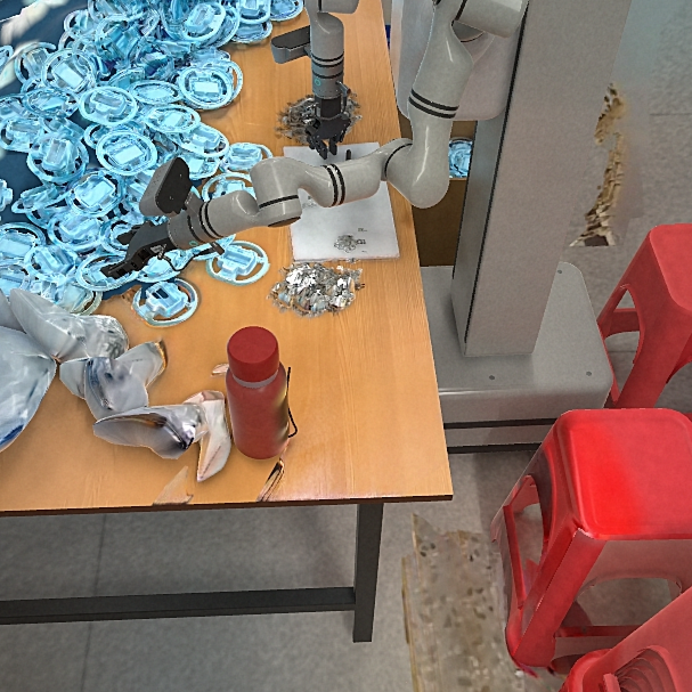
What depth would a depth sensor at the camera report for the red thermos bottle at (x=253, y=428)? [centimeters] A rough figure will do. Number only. 127
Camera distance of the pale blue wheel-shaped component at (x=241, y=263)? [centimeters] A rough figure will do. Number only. 158
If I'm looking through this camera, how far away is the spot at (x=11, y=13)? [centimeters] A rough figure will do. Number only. 200
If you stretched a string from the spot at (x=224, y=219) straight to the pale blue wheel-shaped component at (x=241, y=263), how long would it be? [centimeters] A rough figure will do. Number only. 31
